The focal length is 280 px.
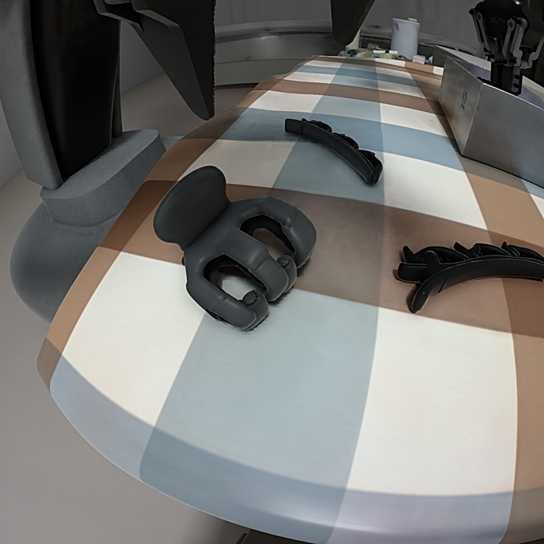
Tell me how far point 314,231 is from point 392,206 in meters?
0.071

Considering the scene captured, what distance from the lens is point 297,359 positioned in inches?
3.62

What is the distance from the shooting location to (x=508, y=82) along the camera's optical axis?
6.29 inches

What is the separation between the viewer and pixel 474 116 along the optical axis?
147 millimetres

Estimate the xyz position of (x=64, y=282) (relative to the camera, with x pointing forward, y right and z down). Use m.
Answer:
(0.351, -0.321, 0.017)

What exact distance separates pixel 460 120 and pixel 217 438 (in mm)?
280

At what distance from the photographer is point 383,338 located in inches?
3.69

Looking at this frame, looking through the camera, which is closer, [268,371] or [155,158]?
[268,371]

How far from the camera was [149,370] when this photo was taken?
9.2 cm

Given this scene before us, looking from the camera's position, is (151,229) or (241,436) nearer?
(241,436)

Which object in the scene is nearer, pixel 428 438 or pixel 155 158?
pixel 428 438

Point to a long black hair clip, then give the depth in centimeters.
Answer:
(349, 148), 16.0 centimeters

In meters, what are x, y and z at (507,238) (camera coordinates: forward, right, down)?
(0.120, 0.135, -0.019)

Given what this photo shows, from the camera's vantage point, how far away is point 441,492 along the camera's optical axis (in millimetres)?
56

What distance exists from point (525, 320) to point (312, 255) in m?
0.106

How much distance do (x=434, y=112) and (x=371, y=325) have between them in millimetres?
285

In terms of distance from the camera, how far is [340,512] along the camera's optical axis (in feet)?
0.191

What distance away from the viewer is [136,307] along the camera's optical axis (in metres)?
0.110
